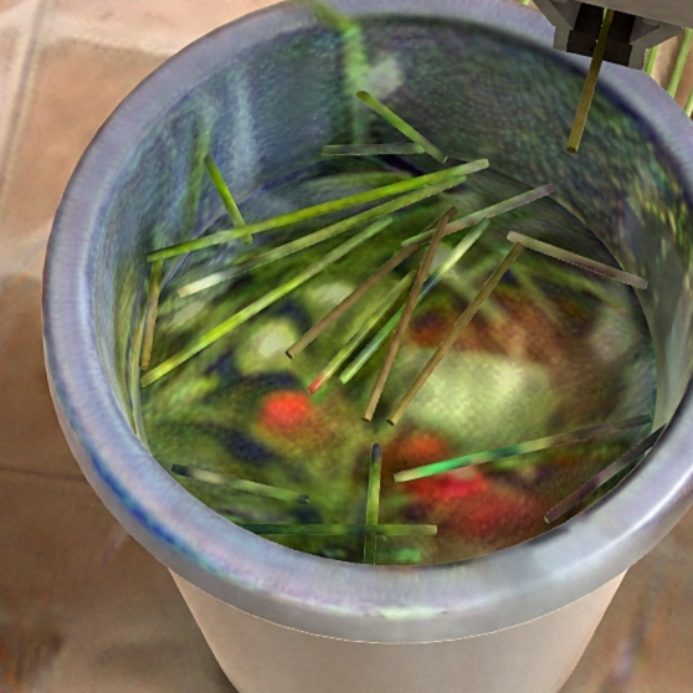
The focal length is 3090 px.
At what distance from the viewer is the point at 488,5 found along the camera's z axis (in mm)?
1169

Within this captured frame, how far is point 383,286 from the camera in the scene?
116.8 cm

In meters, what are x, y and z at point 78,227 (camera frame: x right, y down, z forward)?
(-0.098, -0.043, 1.127)

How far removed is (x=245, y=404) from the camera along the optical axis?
1.16 m

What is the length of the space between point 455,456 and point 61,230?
0.17 metres

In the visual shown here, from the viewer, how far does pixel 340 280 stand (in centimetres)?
117.3

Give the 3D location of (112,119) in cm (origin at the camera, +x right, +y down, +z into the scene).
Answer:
(-8.7, -8.4, 114.9)

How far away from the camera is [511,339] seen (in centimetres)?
116.4

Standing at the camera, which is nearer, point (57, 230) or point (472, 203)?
point (57, 230)

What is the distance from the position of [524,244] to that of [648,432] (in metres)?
0.09

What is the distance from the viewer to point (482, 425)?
1148 millimetres

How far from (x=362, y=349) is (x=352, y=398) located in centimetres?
2.0

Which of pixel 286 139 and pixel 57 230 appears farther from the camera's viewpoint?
pixel 286 139

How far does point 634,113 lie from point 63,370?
23.2 cm

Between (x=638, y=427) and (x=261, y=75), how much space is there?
0.642 ft

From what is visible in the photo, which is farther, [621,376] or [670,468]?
[621,376]

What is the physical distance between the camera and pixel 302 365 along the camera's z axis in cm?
115.8

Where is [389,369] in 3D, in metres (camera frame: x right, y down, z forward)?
(0.016, 0.009, 1.145)

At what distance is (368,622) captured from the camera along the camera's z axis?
1.07 m

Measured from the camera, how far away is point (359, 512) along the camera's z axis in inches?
44.94

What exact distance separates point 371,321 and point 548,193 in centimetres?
8.7
